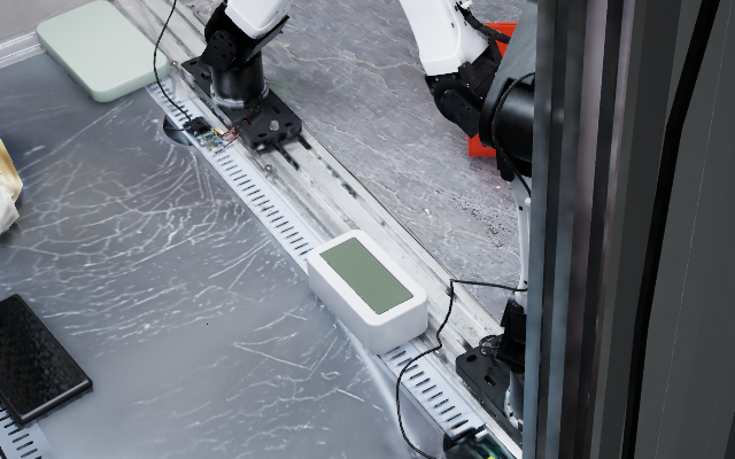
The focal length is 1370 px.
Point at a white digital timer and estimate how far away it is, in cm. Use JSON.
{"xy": [357, 270], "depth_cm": 142.2}
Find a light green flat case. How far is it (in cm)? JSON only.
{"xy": [126, 67], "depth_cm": 174.6}
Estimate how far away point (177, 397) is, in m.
1.369
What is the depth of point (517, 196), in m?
1.099
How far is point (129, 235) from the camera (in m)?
1.547
